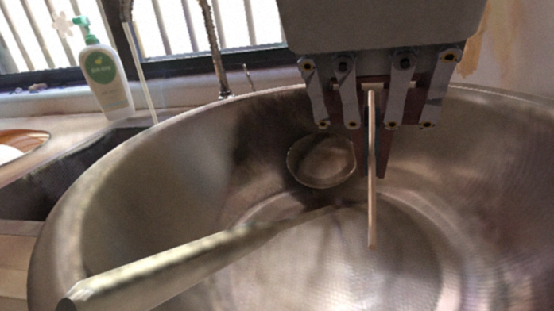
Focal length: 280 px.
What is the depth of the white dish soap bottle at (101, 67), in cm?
68.9
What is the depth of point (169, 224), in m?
0.264
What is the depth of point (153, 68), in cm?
89.8
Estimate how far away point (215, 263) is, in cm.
13.0
